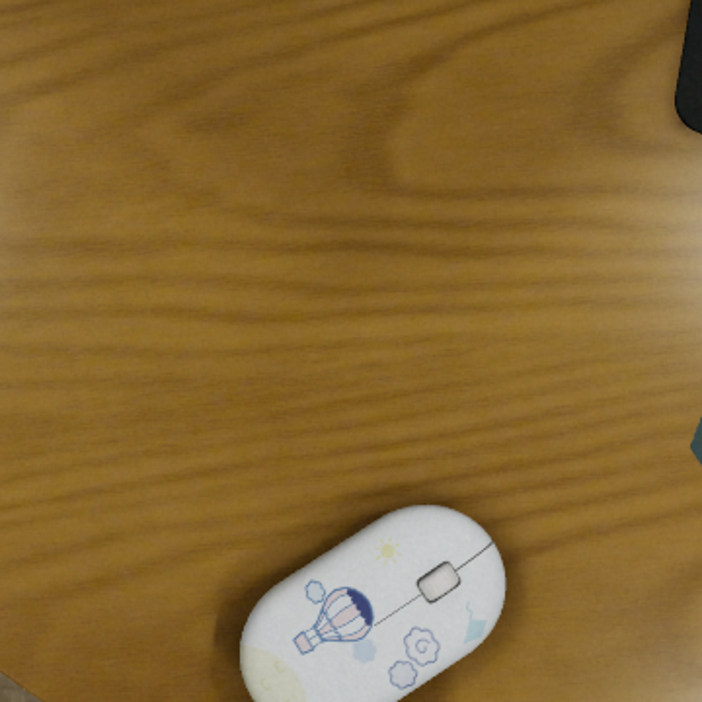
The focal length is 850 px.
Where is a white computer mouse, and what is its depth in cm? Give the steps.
Location: (410, 630)
Edges: (328, 551), (416, 688)
Span in the image = √((416 - 328)² + (688 - 551)²) = 163 px
Real span ≈ 5.9 cm
Depth = focal length · real span / span in the image = 850 · 5.9 / 163 = 30.8 cm
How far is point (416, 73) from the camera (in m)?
0.351
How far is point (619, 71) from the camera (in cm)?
34.5
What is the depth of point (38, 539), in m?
0.351
